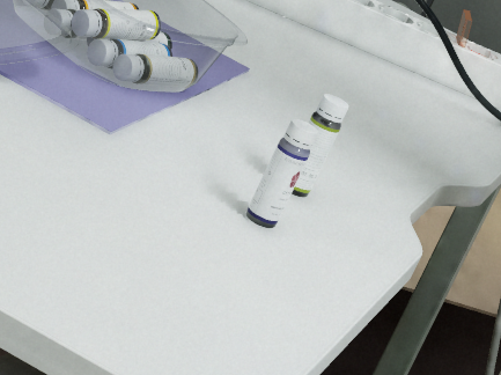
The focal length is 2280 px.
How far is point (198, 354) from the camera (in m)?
1.36
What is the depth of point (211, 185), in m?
1.65
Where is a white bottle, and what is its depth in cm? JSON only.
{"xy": [273, 200], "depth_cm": 160.5}
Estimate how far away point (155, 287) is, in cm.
142.4
